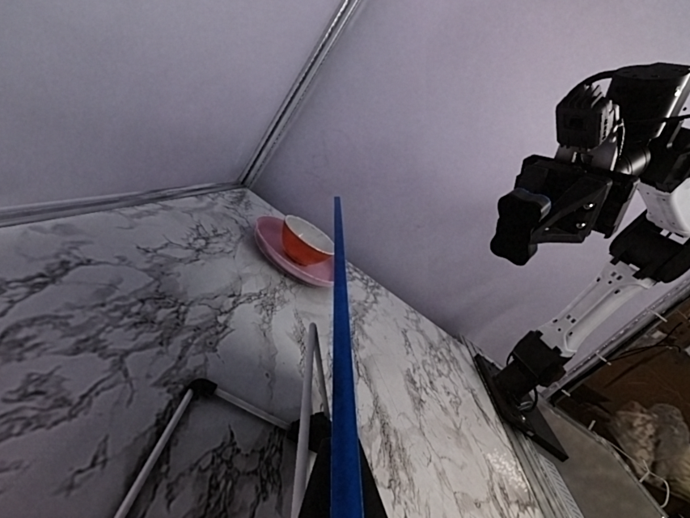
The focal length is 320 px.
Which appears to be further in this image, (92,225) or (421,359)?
(421,359)

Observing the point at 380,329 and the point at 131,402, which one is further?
the point at 380,329

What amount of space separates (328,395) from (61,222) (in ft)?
1.146

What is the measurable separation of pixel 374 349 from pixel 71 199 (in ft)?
1.557

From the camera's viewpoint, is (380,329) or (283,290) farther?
(380,329)

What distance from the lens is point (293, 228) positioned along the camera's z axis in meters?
0.646

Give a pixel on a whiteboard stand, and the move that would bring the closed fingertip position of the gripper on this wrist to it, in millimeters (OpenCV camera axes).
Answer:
[307,437], offset (-19, 34, 69)

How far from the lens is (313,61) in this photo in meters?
0.772

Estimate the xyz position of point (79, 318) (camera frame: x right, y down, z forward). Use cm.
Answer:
(-22.3, 5.0, 25.7)

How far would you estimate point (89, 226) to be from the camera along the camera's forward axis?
0.349 metres

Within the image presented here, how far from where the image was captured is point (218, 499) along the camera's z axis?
22.0 centimetres

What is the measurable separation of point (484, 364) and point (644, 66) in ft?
2.027

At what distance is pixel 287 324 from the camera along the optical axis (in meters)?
0.440

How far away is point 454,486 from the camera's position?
391 mm

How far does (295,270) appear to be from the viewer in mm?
536

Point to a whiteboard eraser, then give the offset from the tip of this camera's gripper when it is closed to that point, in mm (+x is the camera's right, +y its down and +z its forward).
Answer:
[514,210], offset (156, -100, 220)

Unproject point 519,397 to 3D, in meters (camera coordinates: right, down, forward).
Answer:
(0.358, 0.289, 0.700)

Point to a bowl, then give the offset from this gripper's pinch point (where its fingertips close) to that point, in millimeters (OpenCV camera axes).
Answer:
(301, 246), offset (-79, -77, 471)

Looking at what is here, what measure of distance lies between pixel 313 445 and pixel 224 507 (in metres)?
0.095

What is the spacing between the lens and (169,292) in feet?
1.137
